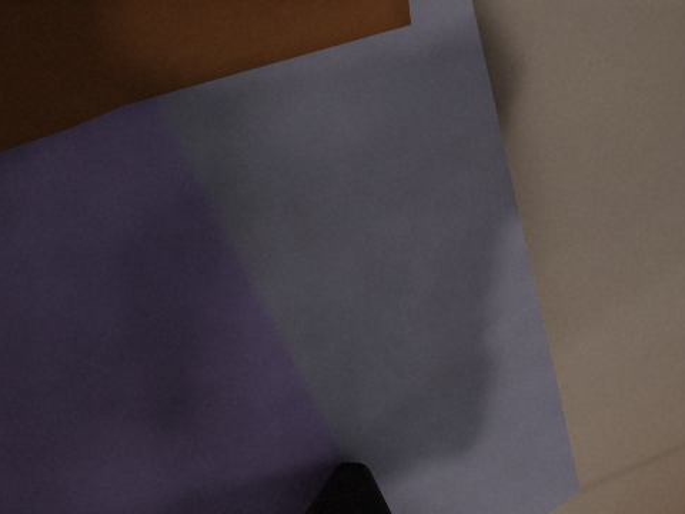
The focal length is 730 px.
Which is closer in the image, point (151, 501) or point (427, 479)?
point (151, 501)

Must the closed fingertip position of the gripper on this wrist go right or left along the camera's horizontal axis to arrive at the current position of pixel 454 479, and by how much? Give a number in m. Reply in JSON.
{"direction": "right", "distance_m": 0.018}

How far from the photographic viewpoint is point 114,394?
9.1 centimetres

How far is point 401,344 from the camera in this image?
107 mm

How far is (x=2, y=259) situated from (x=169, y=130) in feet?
0.073

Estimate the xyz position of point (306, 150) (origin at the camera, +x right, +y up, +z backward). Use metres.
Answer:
(-0.004, 0.013, -0.088)

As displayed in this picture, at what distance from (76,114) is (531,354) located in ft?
0.259

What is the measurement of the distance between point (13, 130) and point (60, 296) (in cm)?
1.9

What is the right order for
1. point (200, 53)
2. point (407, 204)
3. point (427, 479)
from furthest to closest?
point (427, 479) → point (407, 204) → point (200, 53)

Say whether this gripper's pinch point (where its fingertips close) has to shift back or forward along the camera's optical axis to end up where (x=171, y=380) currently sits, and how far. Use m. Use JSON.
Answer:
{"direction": "back", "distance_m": 0.019}

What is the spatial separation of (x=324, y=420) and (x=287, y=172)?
1.53 inches

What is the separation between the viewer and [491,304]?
0.111 m

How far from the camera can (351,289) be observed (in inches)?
3.90

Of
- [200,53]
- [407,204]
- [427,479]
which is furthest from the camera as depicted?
[427,479]

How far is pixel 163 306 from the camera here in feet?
0.291

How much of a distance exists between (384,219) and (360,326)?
16mm

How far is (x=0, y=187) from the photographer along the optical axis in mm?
76

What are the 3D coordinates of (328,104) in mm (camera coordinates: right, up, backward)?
(-2, 18, -87)

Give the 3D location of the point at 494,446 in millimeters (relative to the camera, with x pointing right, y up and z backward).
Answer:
(26, -32, -125)

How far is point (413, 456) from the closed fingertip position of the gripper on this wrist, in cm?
1.2

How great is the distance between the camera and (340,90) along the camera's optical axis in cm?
8.7

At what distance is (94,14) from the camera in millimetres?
66

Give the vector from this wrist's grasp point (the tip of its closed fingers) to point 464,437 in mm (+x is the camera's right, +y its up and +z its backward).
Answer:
(19, 7, -8)

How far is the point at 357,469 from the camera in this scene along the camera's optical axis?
0.105 metres

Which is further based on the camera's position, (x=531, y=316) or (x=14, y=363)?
(x=531, y=316)
